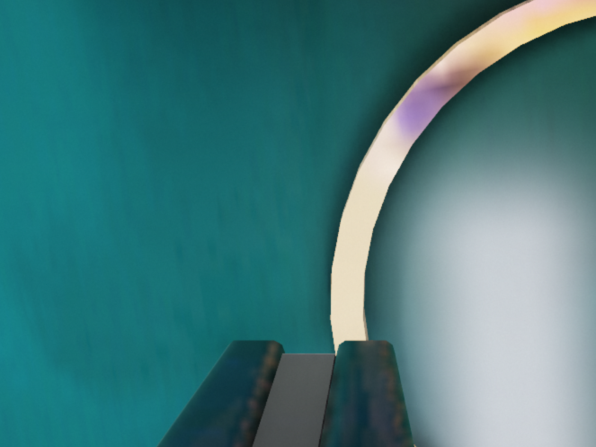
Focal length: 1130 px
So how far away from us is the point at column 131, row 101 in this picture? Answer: 0.150 meters.
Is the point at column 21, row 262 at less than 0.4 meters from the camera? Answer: Yes.
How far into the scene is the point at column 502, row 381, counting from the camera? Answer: 0.155 meters.
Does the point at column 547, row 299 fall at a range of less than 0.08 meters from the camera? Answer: No.
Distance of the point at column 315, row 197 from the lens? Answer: 0.151 meters.
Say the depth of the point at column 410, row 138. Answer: 0.142 meters.
